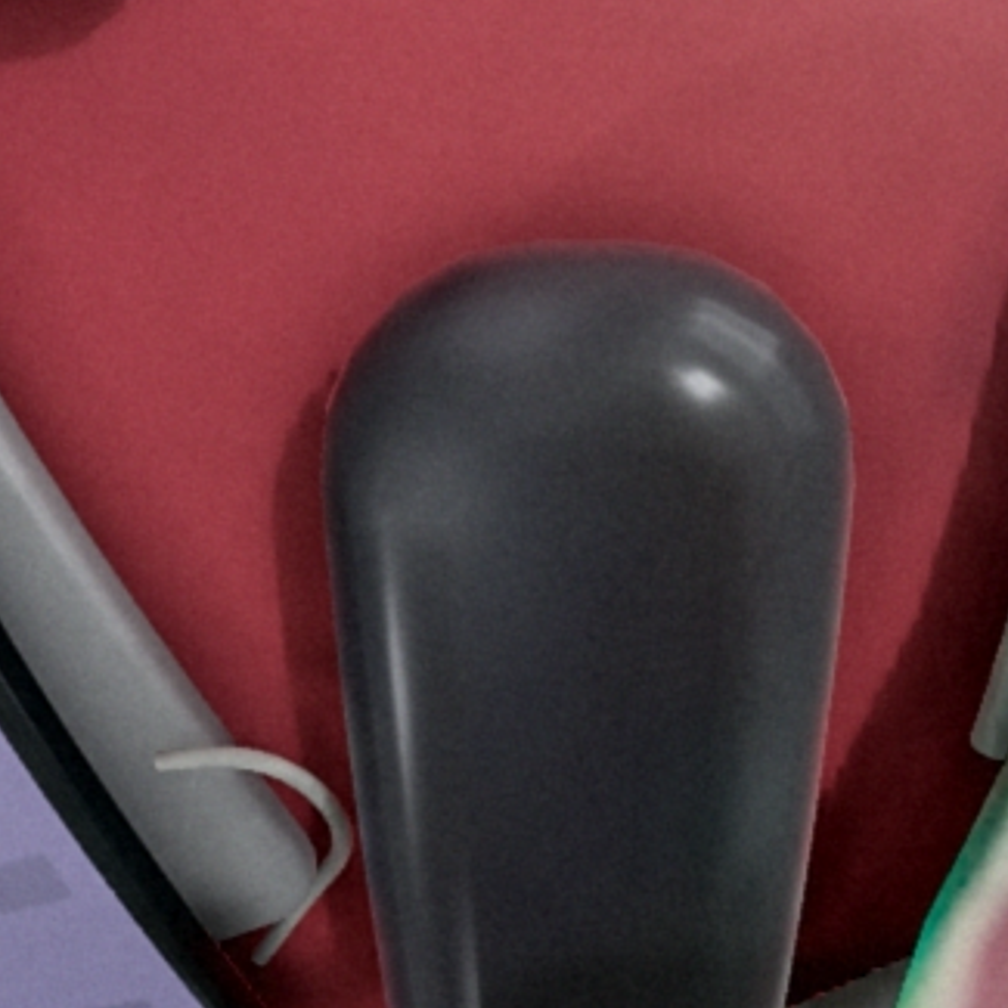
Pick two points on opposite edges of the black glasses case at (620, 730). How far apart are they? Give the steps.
Real span ≈ 4.6 cm
Edge pixels: (347, 730), (828, 730)
Span in pixels = 828 - 347 = 481 px
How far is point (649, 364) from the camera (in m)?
0.084
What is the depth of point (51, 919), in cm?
12.7
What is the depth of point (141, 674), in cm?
12.2
